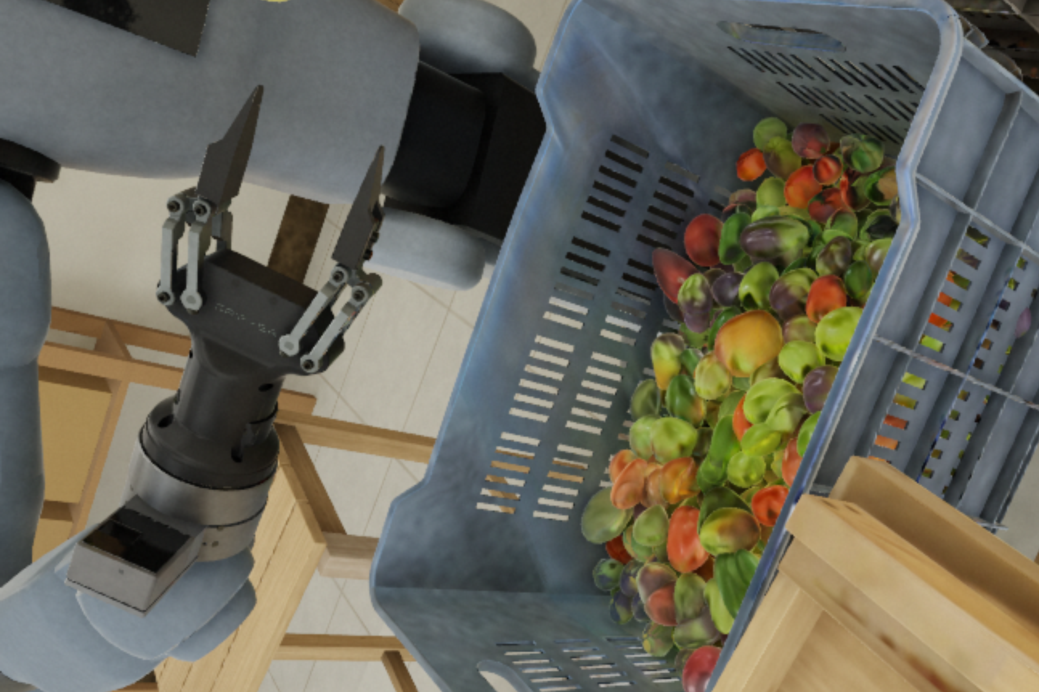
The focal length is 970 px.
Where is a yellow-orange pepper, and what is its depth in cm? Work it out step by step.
Pixel: (753, 337)
Edge pixels: (721, 361), (775, 320)
Apparent span = √((775 − 721)² + (361 − 320)²) = 68 px
Real span ≈ 6.0 cm
Depth = focal length × real span ÷ apparent span = 970 × 6.0 ÷ 68 = 85.6 cm
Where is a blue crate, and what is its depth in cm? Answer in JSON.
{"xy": [435, 556], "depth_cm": 92.3}
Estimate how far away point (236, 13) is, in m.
0.736
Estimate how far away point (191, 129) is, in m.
0.747
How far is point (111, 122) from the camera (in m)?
0.719
